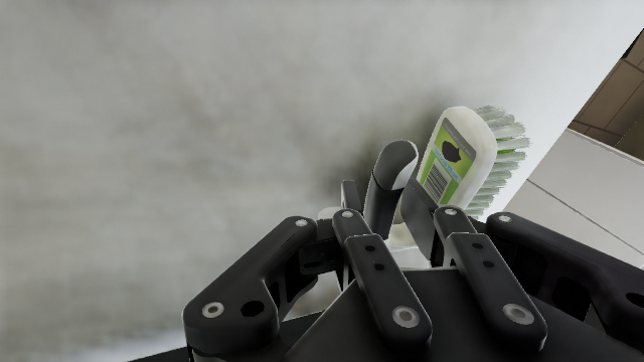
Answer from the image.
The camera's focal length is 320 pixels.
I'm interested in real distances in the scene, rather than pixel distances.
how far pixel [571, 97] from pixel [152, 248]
Looks like 275 mm.
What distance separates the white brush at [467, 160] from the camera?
Somewhere near 151 mm.
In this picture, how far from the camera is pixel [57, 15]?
It's 94 mm away.
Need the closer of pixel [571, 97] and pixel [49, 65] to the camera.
That's pixel [49, 65].
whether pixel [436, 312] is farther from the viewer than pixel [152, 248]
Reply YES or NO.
NO
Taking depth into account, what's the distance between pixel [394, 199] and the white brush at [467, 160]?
approx 39 mm
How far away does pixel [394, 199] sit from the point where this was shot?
Pixel [394, 199] sits about 164 mm away.
